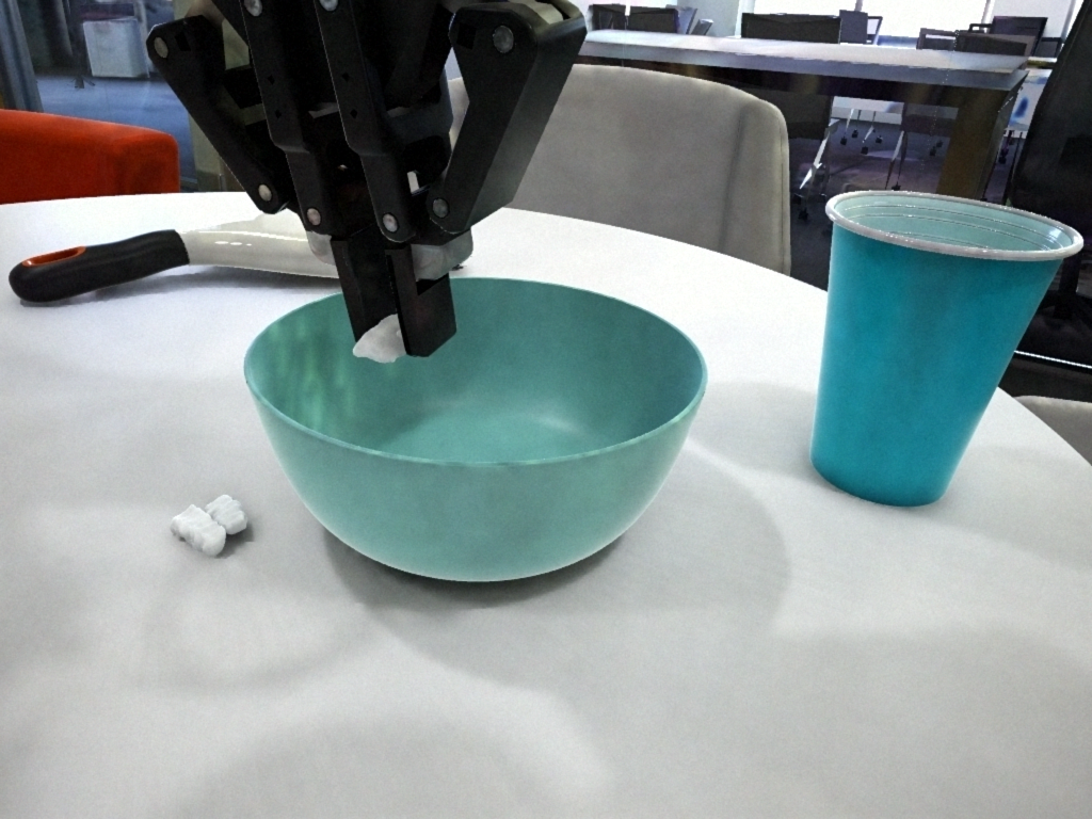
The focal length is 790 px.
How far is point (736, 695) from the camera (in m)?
0.245
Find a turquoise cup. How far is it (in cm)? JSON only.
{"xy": [915, 386], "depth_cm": 31.2}
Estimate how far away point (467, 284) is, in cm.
37.4
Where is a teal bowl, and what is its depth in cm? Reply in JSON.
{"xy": [496, 449], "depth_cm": 36.2}
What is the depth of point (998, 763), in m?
0.227
